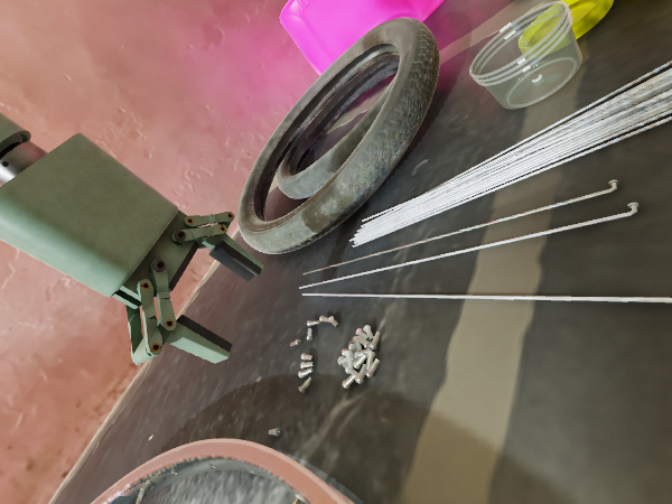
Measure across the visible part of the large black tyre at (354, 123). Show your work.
Actual size: about 36.5 cm
Edge pixels: (252, 247), (431, 32)
Size in the image = sqrt((431 - 252)^2 + (247 - 32)^2) = 280 px
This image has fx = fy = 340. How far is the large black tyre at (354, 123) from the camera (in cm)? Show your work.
Distance = focal length * actual size / size in the image = 340 * 36.5 / 280 = 44.3 cm
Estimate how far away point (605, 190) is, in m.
0.197
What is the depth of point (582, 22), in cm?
30.0
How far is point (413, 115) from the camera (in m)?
0.387
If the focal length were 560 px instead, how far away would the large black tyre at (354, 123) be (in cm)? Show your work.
Distance = focal length * actual size / size in the image = 560 * 36.5 / 280 = 73.0 cm
